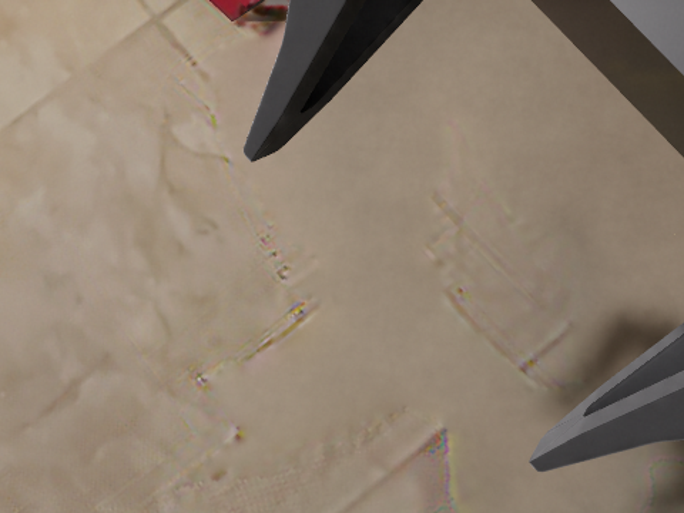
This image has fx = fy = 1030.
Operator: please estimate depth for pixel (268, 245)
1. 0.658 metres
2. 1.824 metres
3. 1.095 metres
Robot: 3
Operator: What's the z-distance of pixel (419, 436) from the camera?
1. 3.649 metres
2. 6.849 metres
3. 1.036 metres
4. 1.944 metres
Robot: 3
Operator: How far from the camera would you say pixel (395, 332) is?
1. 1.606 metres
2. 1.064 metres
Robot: 2
